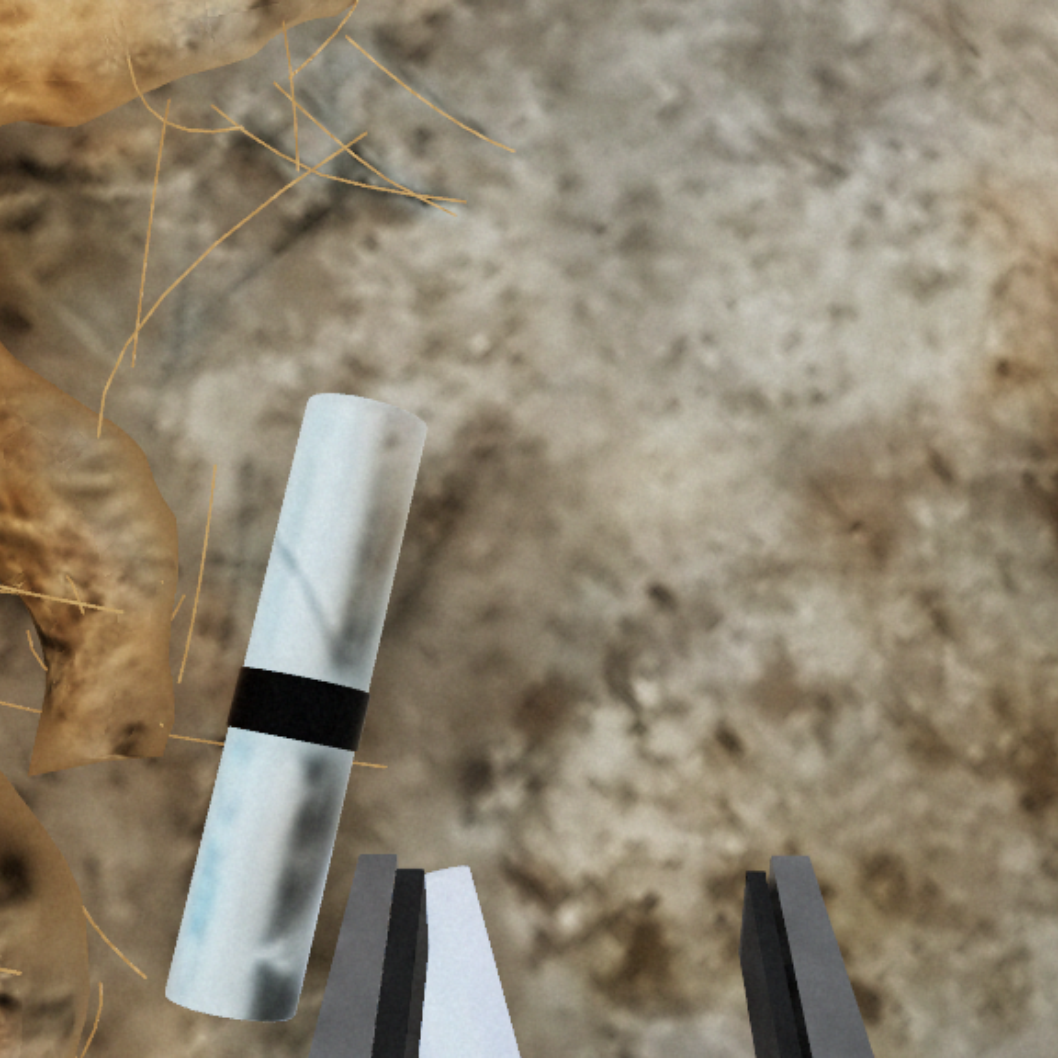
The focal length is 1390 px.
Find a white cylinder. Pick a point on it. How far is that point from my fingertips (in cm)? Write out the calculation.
Where the fingertips would meet: at (583, 907), depth ≈ 15.1 cm
White cylinder: at (256, 851), depth ≈ 19.4 cm
Forward = object depth - fingertip depth = 19.4 - 15.1 = 4.3 cm
Right of the fingertips ≈ -4.4 cm
Down from the fingertips ≈ 0.4 cm
Total distance = √(forward² + right² + down²) = √(4.3² + (-4.4)² + 0.4²) = 6.2 cm
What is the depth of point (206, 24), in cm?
20.8
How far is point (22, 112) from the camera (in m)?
0.206
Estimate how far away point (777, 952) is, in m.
0.138
